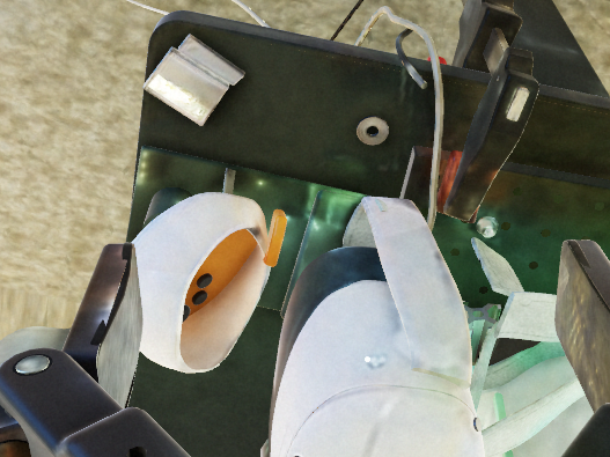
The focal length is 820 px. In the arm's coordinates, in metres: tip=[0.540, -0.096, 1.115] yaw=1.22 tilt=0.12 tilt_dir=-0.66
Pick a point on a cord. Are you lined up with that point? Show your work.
Cord: pixel (360, 41)
Spot straight below the gripper: above the picture
Error right in the picture ≈ 0.017 m
Error up in the picture ≈ -0.117 m
Picture right, in the arm's axes = (cos(yaw), sin(yaw)) = (cos(1.22), sin(1.22)) = (0.344, 0.939)
Picture up, in the arm's axes = (-sin(yaw), cos(yaw)) = (-0.939, 0.344)
Move = error right × picture right + error up × picture up = 0.017 × (0.344, 0.939) + (-0.117) × (-0.939, 0.344) = (0.116, -0.024) m
Target = tip + move = (0.540, -0.096) + (0.116, -0.024) = (0.656, -0.120) m
Length of the move = √(0.116² + (-0.024)²) = 0.118 m
Lined up (within 0.02 m)? 0.118 ≥ 0.02, so no
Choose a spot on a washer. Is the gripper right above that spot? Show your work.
Washer: pixel (381, 132)
Spot straight below the gripper: above the picture
Error right in the picture ≈ 0.027 m
Error up in the picture ≈ -0.125 m
Picture right, in the arm's axes = (cos(yaw), sin(yaw)) = (cos(1.22), sin(1.22)) = (0.344, 0.939)
Picture up, in the arm's axes = (-sin(yaw), cos(yaw)) = (-0.939, 0.344)
Move = error right × picture right + error up × picture up = 0.027 × (0.344, 0.939) + (-0.125) × (-0.939, 0.344) = (0.127, -0.018) m
Target = tip + move = (0.540, -0.096) + (0.127, -0.018) = (0.667, -0.114) m
Length of the move = √(0.127² + (-0.018)²) = 0.128 m
Lined up (within 0.02 m)? 0.128 ≥ 0.02, so no
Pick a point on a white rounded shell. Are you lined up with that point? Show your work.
White rounded shell: pixel (184, 322)
Spot straight below the gripper: above the picture
Error right in the picture ≈ -0.082 m
Error up in the picture ≈ -0.200 m
Picture right, in the arm's axes = (cos(yaw), sin(yaw)) = (cos(1.22), sin(1.22)) = (0.344, 0.939)
Picture up, in the arm's axes = (-sin(yaw), cos(yaw)) = (-0.939, 0.344)
Move = error right × picture right + error up × picture up = -0.082 × (0.344, 0.939) + (-0.200) × (-0.939, 0.344) = (0.160, -0.146) m
Target = tip + move = (0.540, -0.096) + (0.160, -0.146) = (0.700, -0.242) m
Length of the move = √(0.160² + (-0.146)²) = 0.217 m
Lined up (within 0.02 m)? 0.217 ≥ 0.02, so no
